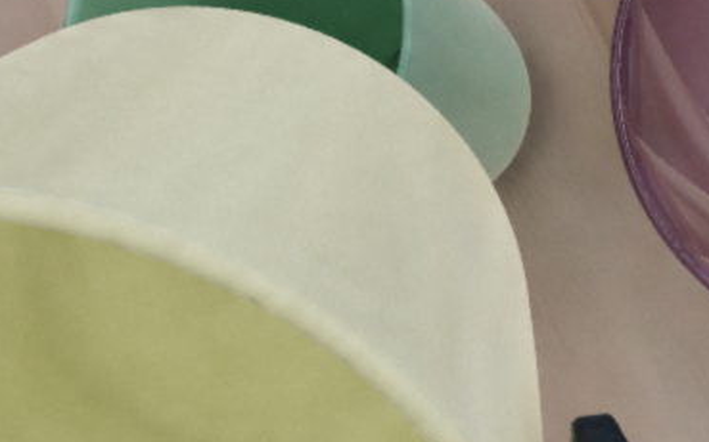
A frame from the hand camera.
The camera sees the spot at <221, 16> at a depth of 14.7cm.
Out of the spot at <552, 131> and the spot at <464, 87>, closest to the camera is the spot at <464, 87>.
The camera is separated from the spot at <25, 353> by 18.5cm.
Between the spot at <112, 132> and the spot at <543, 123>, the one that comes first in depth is the spot at <112, 132>.
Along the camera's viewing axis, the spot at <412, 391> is 8.5cm out.
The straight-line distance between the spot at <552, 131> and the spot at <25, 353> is 21.6cm.
